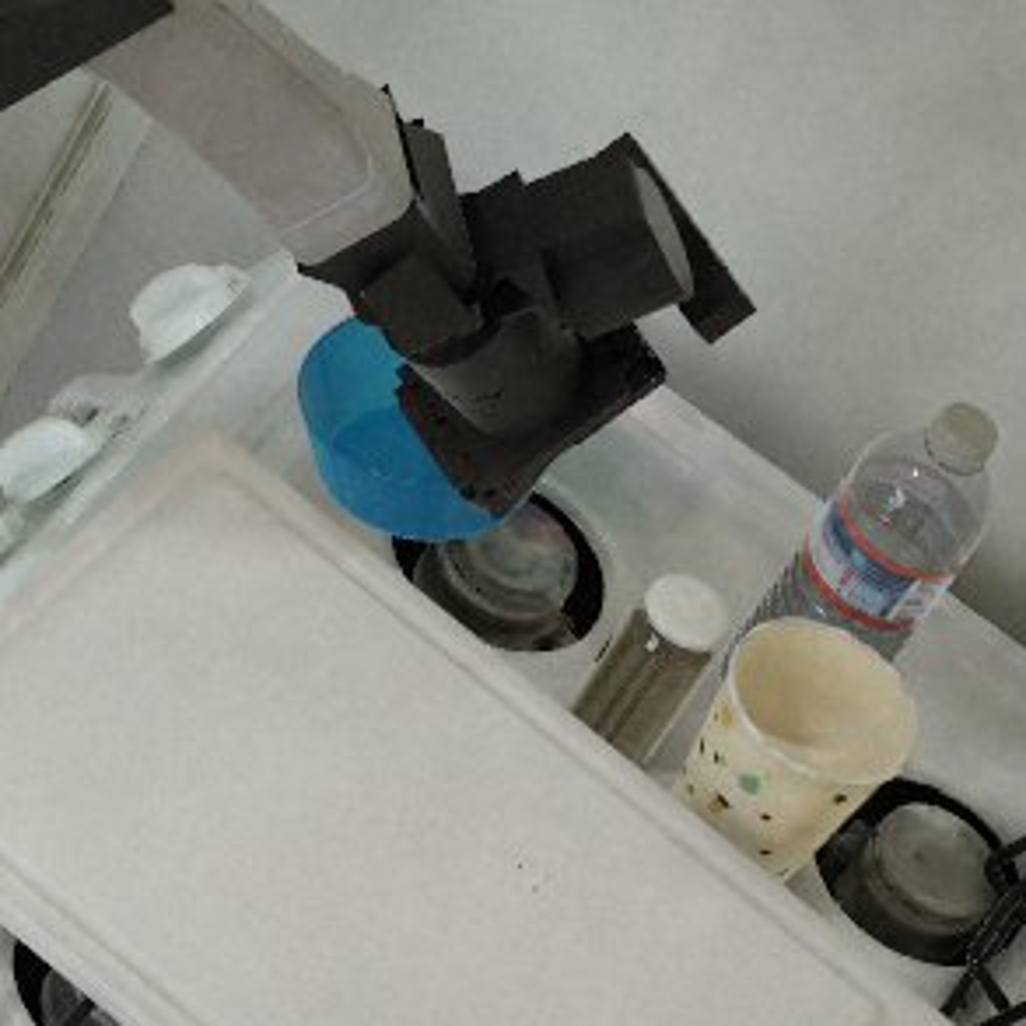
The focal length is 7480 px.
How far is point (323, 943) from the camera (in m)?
3.041
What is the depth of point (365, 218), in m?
2.960
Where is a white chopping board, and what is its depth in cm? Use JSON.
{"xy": [152, 712], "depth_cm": 308.6}
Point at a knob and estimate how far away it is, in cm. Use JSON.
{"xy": [36, 456], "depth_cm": 328.6}
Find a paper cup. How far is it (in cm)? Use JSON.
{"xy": [786, 775], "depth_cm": 314.5}
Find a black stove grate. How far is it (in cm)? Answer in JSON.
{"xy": [978, 975], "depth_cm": 314.9}
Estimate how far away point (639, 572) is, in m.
3.334
